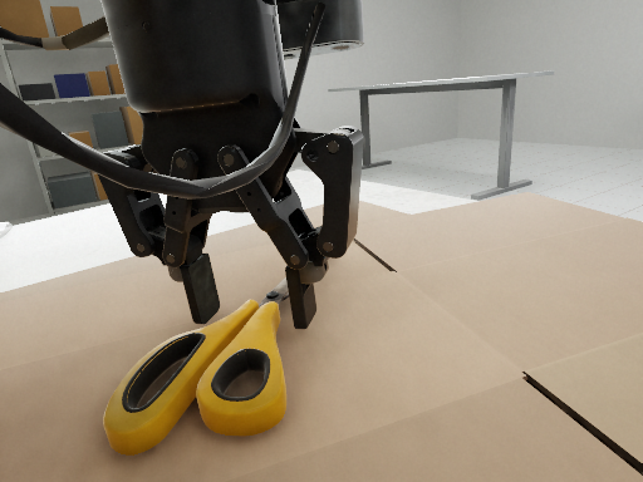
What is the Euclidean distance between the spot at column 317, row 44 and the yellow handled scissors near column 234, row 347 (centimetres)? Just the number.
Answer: 17.4
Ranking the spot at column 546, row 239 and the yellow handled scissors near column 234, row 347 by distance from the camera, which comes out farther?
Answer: spot at column 546, row 239
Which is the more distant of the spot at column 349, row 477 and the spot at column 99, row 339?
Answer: spot at column 99, row 339
